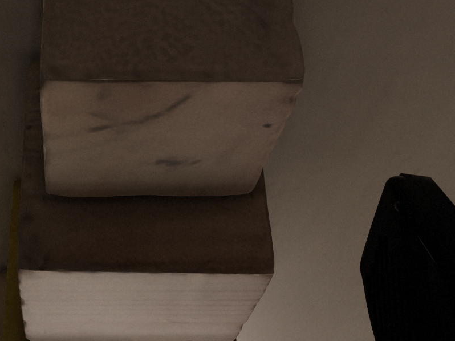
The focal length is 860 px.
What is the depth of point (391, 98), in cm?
20.6
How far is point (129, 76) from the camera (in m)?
0.13
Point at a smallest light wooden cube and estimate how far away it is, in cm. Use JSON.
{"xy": [209, 41], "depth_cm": 13.0}
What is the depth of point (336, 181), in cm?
24.5
